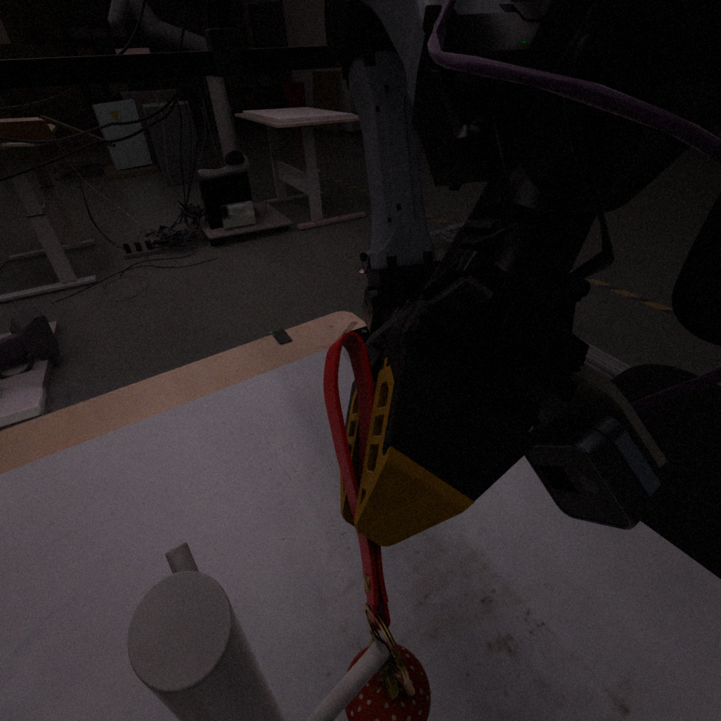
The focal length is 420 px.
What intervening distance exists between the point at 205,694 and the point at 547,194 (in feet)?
0.633

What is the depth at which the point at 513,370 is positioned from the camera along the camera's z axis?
0.159 m

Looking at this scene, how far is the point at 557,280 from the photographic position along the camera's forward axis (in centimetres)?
18.6

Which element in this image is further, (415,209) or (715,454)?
(715,454)

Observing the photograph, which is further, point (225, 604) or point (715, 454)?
point (715, 454)

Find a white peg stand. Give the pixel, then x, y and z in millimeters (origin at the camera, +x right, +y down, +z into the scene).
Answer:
(222,680), at (-28, 65, 86)

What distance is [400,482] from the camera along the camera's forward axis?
0.141m

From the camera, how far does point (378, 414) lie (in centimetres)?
15.8

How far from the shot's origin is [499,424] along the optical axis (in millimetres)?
151

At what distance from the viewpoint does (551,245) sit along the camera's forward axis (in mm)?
183

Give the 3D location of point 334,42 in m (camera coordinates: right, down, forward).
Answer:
(-0.025, -0.298, 0.396)

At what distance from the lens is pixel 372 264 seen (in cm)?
46.5

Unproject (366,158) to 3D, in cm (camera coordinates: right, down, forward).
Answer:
(0.6, -21.2, 44.2)

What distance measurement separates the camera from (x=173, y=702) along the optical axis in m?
0.083

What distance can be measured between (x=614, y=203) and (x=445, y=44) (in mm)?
121

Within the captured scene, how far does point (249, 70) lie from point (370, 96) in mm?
655

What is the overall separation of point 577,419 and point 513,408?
4.9 cm

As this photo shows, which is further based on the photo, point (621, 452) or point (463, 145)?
point (463, 145)
